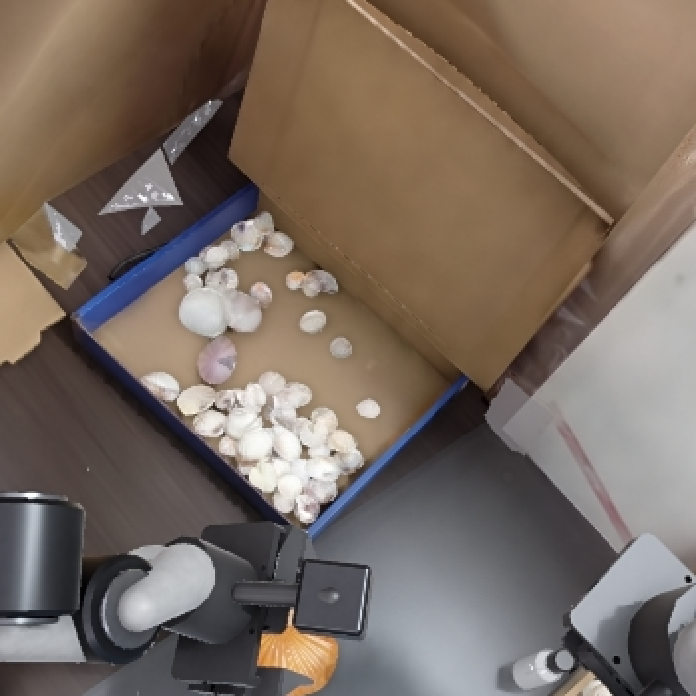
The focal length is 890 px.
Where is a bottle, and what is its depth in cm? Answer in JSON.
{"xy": [527, 677], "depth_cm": 67.7}
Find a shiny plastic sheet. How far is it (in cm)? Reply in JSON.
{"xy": [160, 185], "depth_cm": 81.7}
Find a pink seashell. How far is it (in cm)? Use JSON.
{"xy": [213, 366], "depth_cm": 75.3}
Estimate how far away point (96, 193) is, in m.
0.814
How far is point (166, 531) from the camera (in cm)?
69.9
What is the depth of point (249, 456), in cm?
71.6
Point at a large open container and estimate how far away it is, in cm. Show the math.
Location: (490, 213)
Edge pixels: (180, 441), (459, 71)
Apparent size = sqrt((459 - 180)**2 + (441 - 71)**2) = 463 px
Physical size ~ 34.8 cm
Depth = focal length * physical size / apparent size = 890 * 34.8 / 463 = 66.9 cm
